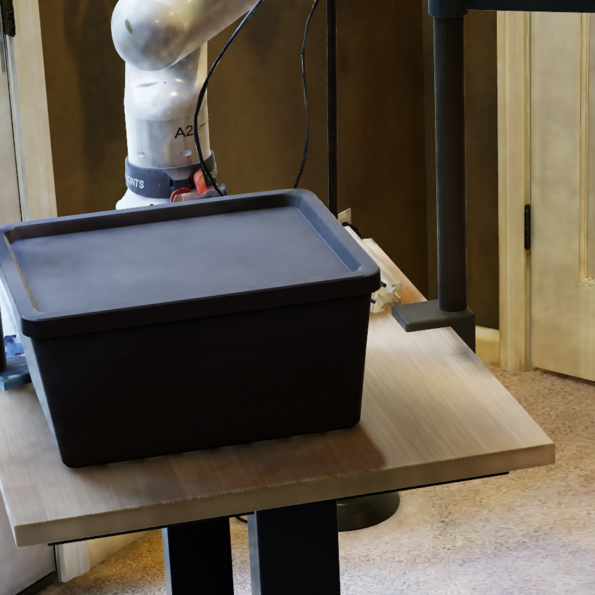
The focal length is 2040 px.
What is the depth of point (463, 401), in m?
2.43
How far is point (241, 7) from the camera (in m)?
2.61
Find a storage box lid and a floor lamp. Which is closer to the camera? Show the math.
Storage box lid: pixel (154, 244), depth: about 245.4 cm
Floor lamp: pixel (332, 106), depth: about 343.0 cm
Comparison: 245.4 < 343.0
Closer to the camera: storage box lid
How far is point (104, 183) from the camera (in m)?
3.41
